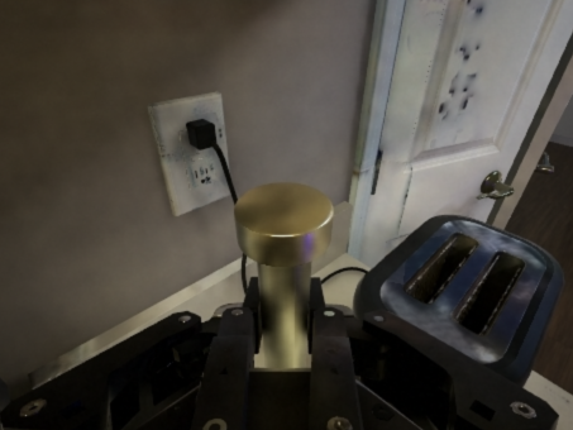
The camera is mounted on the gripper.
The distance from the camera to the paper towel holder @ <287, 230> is 100 millimeters.
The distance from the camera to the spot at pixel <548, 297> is 291 millimeters.
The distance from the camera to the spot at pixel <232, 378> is 80 millimeters.
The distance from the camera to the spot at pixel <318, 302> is 136 millimeters.
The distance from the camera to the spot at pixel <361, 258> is 758 millimeters.
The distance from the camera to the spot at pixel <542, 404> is 76 millimeters.
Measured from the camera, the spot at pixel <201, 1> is 289 millimeters away.
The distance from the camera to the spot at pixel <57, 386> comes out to 84 millimeters.
